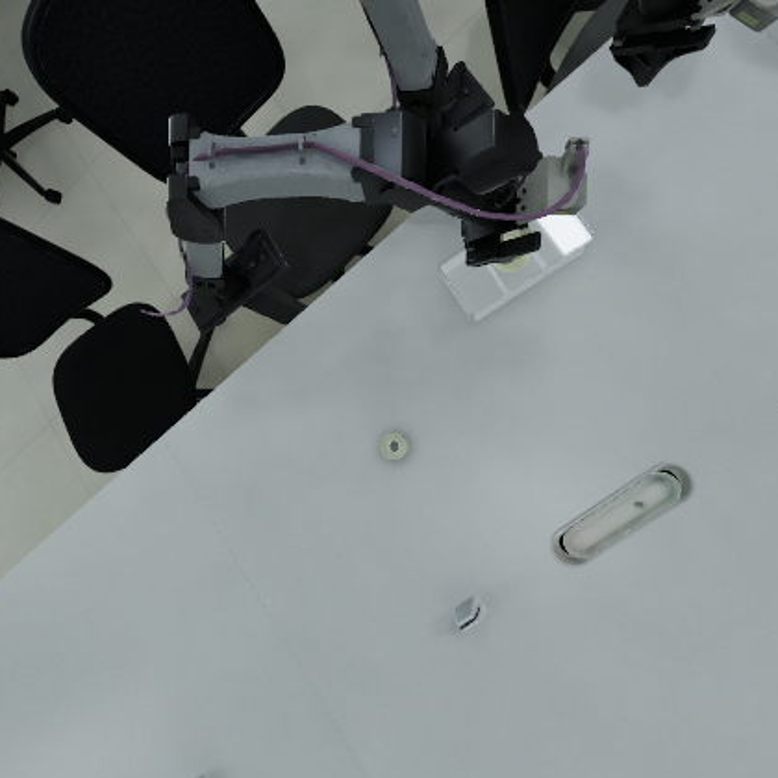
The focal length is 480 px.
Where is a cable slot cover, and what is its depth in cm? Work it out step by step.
Pixel: (639, 510)
Opposite edges: (567, 550), (676, 479)
Apparent span = √((676 − 567)² + (550 − 479)²) = 130 px
Physical span ≈ 19.4 cm
Distance = focal length × physical span ÷ apparent span = 480 × 19.4 ÷ 130 = 71.6 cm
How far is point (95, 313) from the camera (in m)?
1.508
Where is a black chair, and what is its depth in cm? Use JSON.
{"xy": [130, 395], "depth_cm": 141.1}
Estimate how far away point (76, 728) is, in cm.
101.9
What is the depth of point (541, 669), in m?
0.756
